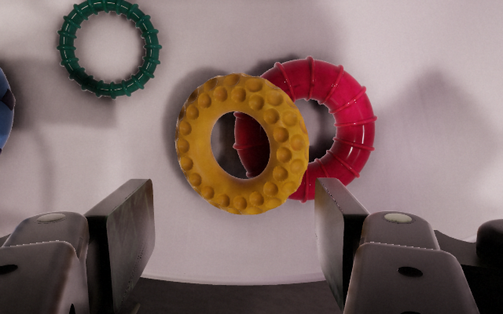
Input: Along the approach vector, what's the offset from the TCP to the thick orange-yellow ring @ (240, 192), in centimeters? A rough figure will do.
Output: 11 cm
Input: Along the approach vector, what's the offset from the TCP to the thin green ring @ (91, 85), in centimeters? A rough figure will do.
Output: 13 cm
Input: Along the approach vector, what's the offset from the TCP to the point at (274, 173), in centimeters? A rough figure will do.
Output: 10 cm
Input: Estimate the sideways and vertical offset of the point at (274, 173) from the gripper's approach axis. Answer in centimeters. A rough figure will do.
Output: 2 cm to the right; 1 cm down
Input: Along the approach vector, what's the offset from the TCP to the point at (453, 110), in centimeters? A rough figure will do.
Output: 16 cm
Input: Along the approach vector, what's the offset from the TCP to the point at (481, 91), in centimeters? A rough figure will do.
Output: 17 cm
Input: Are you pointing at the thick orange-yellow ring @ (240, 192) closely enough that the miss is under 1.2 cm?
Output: No
